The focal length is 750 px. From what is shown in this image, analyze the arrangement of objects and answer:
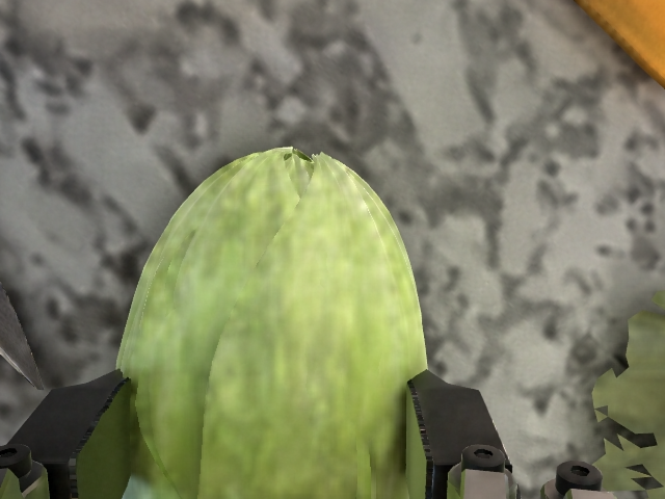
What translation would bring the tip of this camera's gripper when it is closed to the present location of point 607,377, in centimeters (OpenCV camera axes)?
(8.3, 0.6, 1.7)

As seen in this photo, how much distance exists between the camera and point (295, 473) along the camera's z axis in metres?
0.14

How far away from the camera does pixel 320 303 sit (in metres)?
0.14

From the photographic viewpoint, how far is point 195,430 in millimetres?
137

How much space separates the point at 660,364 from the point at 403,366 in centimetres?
8.3

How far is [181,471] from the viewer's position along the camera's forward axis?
0.14m

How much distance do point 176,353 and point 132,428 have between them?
20mm

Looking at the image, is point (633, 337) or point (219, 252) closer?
point (219, 252)

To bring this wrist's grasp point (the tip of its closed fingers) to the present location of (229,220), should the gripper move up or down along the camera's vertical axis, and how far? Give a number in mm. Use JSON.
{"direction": "up", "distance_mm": 32}

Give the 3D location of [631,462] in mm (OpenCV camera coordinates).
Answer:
(80, 57, 200)

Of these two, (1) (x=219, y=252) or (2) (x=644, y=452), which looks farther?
(2) (x=644, y=452)

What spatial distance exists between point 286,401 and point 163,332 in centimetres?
2.8

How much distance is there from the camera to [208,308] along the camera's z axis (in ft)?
0.45

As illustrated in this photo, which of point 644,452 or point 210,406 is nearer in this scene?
point 210,406

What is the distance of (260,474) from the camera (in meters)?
0.13

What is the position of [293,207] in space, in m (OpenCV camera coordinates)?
(-0.007, -0.008, 0.142)

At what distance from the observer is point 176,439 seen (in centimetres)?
13.9

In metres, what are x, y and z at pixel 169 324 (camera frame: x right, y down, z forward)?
(-0.031, 0.014, 0.141)

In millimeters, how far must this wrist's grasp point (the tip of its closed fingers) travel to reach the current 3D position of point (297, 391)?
43

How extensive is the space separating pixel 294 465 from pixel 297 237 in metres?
0.04

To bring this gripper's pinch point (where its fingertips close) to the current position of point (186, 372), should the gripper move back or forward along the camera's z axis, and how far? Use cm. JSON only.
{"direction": "back", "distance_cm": 3.9}

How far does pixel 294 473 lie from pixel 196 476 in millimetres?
18

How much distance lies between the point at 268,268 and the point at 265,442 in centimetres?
3.1

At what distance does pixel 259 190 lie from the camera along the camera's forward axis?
0.14m

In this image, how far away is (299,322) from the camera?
135 millimetres
